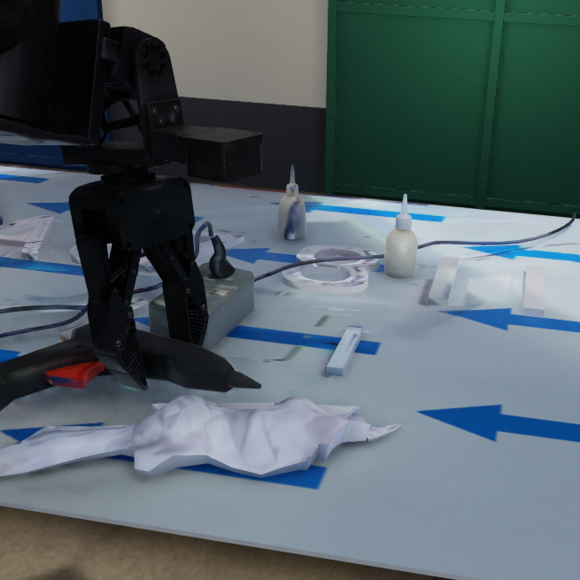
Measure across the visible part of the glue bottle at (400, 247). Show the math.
Real size ~ 6.2 cm
Edges: (399, 278), (402, 229)
Apparent size = sqrt((402 - 399)**2 + (278 - 229)**2) = 49 px
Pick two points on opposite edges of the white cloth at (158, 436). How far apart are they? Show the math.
Real size ~ 28.4 cm
Edges: (27, 437), (385, 435)
Apparent size = sqrt((385 - 27)**2 + (437 - 435)**2) = 358 px
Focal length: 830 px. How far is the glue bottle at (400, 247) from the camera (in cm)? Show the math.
Distance = focal length * real size / apparent size = 830 * 6.2 / 49 = 105.0 cm
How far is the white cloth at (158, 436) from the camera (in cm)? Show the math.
Distance = focal length * real size / apparent size = 830 * 28.4 / 358 = 65.8 cm
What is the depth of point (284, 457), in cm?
64.7
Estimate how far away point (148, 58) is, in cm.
59.9
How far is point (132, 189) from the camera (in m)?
0.630
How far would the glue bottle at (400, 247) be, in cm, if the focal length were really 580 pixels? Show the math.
Distance = focal length * real size / apparent size = 580 * 6.2 / 49 = 73.4 cm
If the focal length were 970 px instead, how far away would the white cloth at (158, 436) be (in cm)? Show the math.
Distance = focal length * real size / apparent size = 970 * 28.4 / 358 = 76.9 cm
